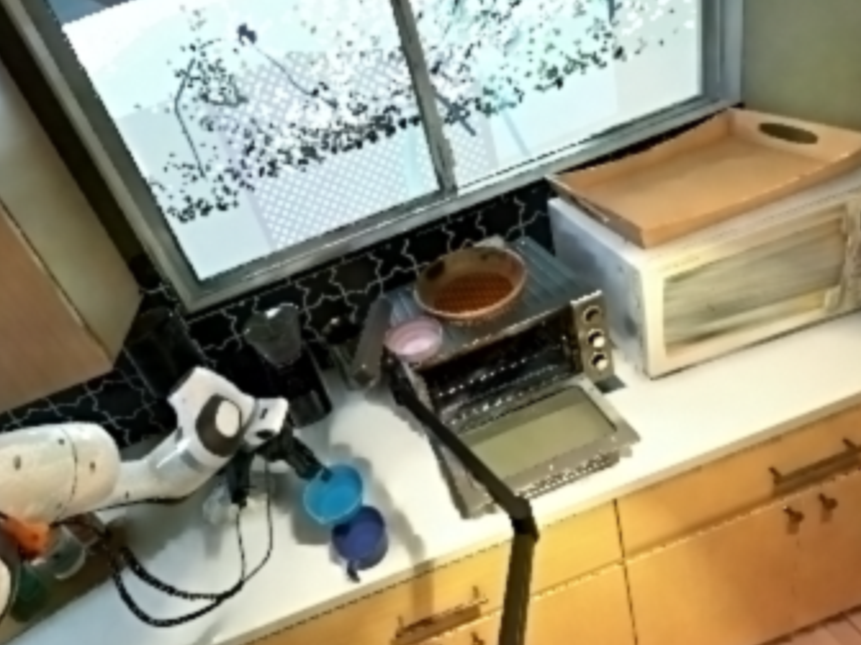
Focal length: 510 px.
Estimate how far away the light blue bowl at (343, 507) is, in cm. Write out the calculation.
Physical span ≈ 11.9 cm
Edges: (313, 516), (359, 470)
Span in the image = sqrt((359 - 313)^2 + (516 - 470)^2) = 65 px
Depth = focal length * physical span / span in the image = 510 * 11.9 / 65 = 93.4 cm
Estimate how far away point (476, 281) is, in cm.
118.7
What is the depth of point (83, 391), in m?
1.408
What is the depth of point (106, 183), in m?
1.196
